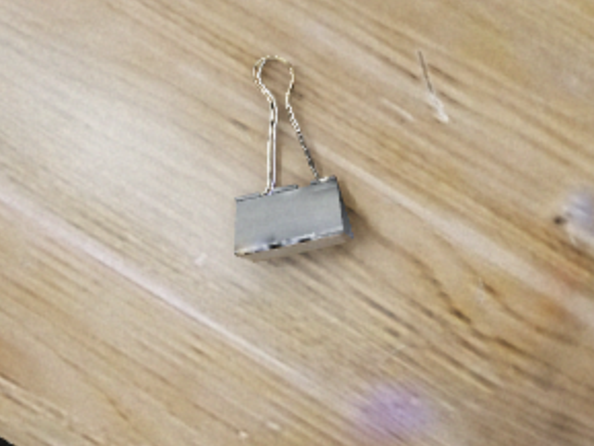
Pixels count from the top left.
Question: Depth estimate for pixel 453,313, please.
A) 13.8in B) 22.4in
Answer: A

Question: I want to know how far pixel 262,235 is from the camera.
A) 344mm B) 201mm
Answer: A

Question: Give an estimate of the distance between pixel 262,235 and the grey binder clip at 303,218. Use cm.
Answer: 2.1cm

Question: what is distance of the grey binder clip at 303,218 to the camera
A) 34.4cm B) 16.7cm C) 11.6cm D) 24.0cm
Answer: A

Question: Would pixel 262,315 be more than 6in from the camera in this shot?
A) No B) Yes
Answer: B

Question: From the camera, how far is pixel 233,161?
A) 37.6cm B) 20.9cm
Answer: A

